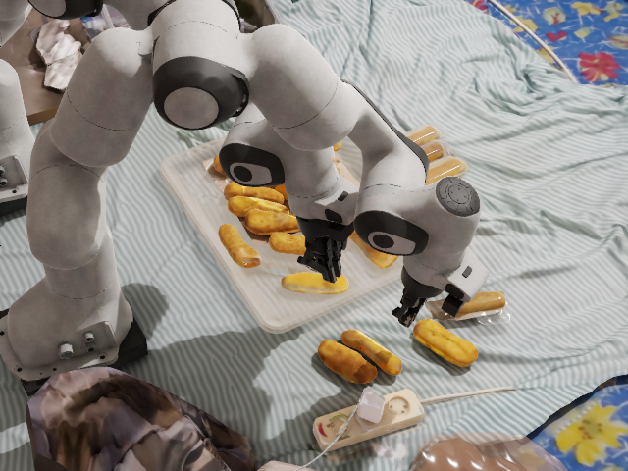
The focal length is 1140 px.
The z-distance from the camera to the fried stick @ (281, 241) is 2.1 m.
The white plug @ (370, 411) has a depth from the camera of 1.8 m.
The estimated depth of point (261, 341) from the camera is 2.0 m.
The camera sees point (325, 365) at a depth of 1.9 m.
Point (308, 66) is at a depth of 1.4 m.
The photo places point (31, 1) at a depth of 1.6 m.
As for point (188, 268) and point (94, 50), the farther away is point (188, 268).
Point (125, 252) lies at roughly 2.1 m from the camera.
